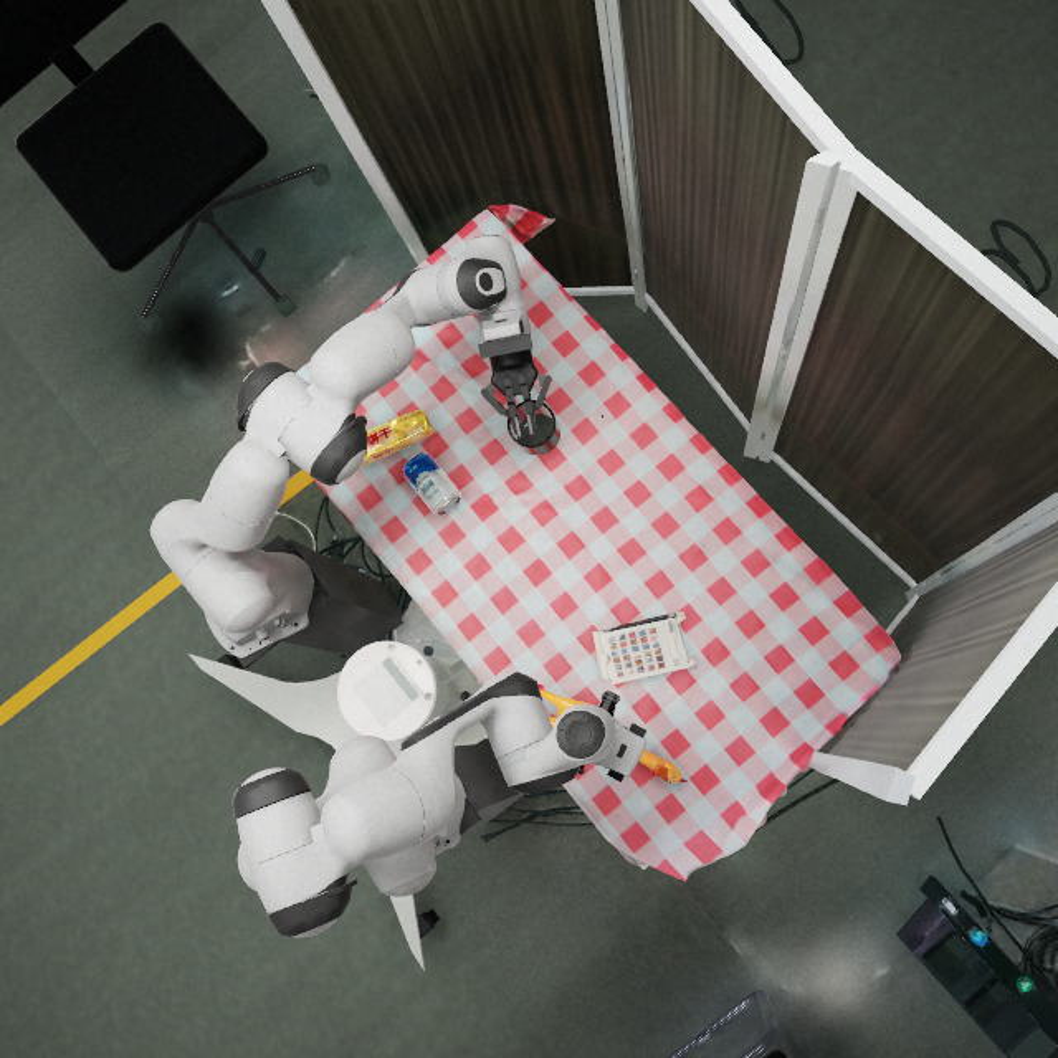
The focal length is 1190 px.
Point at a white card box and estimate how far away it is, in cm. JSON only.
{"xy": [645, 653], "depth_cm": 218.8}
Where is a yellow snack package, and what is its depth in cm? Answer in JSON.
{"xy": [379, 442], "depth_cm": 228.1}
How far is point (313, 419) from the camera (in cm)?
177.4
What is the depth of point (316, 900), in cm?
150.5
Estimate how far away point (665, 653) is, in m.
2.18
